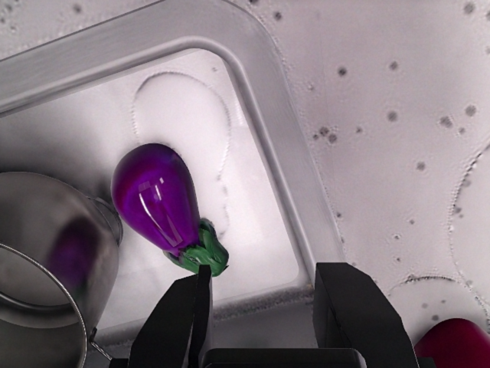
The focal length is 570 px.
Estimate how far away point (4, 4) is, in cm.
17.8
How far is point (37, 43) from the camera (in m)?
0.18
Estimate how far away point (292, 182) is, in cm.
19.7
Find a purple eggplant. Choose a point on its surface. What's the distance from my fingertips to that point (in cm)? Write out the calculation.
Where the fingertips would meet: at (264, 297), depth ~ 17.1 cm
Purple eggplant: at (137, 188), depth ~ 25.6 cm
Forward = object depth - fingertip depth = 25.6 - 17.1 = 8.5 cm
Right of the fingertips ~ -5.5 cm
Down from the fingertips ~ -3.2 cm
Total distance = sqrt(forward**2 + right**2 + down**2) = sqrt(8.5**2 + (-5.5)**2 + (-3.2)**2) = 10.6 cm
